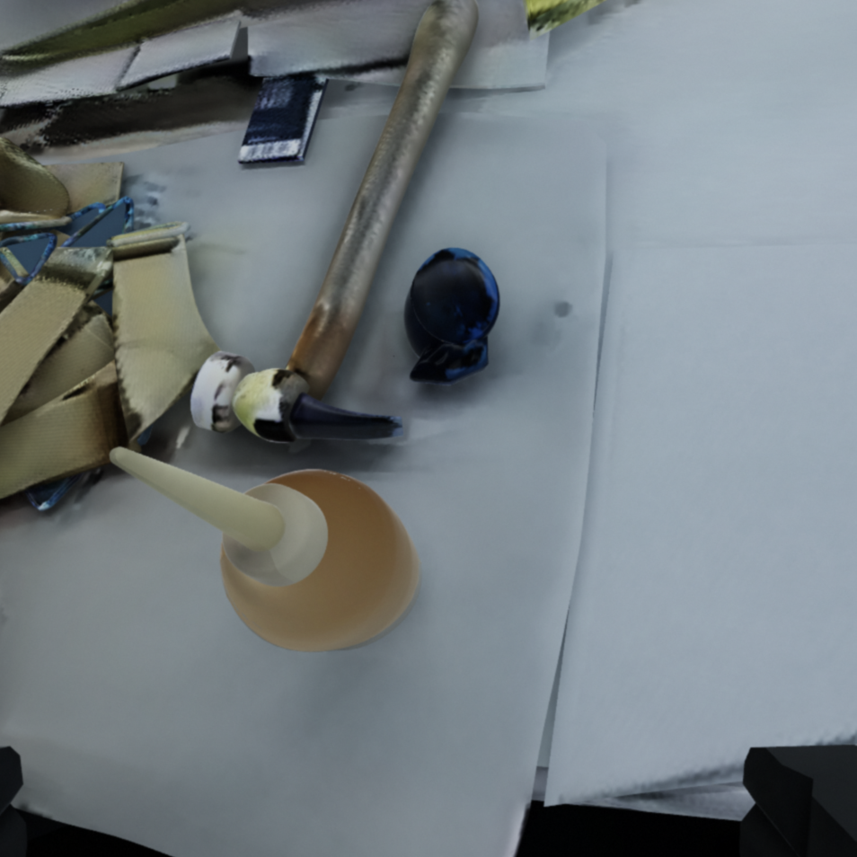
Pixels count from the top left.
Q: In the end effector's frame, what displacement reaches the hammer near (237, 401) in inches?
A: 3 left; 1 up; 9 forward
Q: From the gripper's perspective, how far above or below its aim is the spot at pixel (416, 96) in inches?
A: 7 up
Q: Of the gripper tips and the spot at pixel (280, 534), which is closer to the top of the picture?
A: The spot at pixel (280, 534).
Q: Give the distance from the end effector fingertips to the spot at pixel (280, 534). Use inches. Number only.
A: 5
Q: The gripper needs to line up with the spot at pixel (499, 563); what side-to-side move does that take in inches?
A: 2 right
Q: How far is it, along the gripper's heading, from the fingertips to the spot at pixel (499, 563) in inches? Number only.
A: 8
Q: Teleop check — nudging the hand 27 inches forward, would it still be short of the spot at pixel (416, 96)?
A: No.
